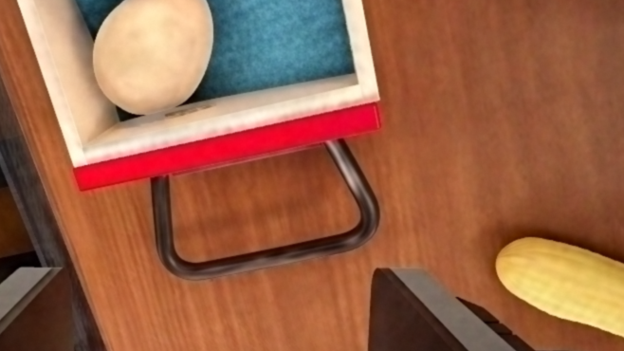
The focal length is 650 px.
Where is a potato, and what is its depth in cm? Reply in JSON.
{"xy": [143, 69], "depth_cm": 23.1}
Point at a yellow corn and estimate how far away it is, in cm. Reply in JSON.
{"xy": [615, 304], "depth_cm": 28.1}
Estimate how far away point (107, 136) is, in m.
0.25
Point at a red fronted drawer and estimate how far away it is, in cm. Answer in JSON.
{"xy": [266, 130], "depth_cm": 22.4}
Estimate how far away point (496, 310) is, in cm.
32.5
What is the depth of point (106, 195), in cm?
33.5
